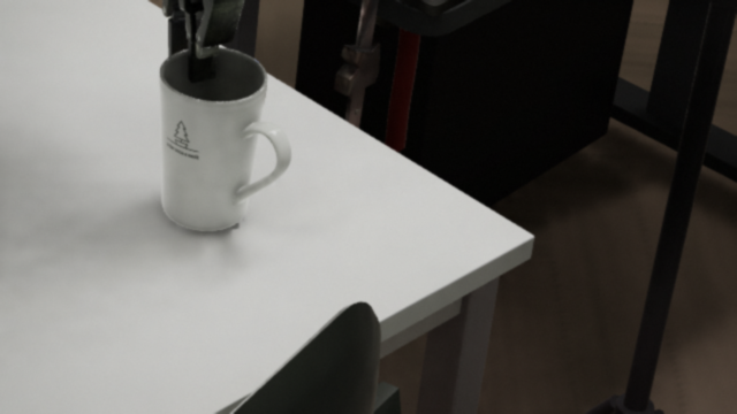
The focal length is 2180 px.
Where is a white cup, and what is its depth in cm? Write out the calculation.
Location: (207, 132)
Edges: (223, 48), (227, 227)
Apparent span = sqrt((227 - 223)^2 + (227 - 48)^2) = 179 px
Actual span: about 14.3 cm
Depth = focal length * actual span / apparent span = 2180 * 14.3 / 179 = 174.2 cm
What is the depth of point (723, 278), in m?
3.062
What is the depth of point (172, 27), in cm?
173.9
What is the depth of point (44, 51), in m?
1.951
